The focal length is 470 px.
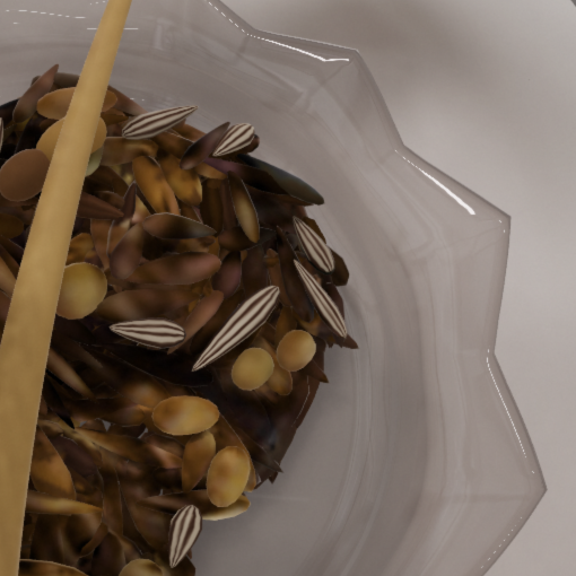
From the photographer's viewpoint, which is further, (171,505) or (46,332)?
(171,505)

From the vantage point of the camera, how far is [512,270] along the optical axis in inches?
5.55

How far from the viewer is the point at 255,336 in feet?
0.327

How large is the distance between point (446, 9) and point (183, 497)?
0.242 m

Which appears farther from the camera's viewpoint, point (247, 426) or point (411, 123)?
point (411, 123)

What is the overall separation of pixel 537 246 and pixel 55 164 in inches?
5.85

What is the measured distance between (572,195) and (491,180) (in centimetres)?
4.3

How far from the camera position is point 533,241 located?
149 mm

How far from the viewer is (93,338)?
89mm

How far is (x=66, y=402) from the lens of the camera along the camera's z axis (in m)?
0.084

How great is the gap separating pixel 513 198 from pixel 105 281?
0.138 m

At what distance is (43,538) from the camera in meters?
0.068

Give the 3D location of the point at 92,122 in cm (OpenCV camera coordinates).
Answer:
(-3.2, -2.7, 7.0)

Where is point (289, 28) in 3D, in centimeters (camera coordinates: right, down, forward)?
(0.4, -10.1, 16.6)

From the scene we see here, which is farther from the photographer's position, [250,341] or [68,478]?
[250,341]

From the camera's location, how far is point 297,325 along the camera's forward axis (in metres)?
0.104

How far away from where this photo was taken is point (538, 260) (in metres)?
0.146
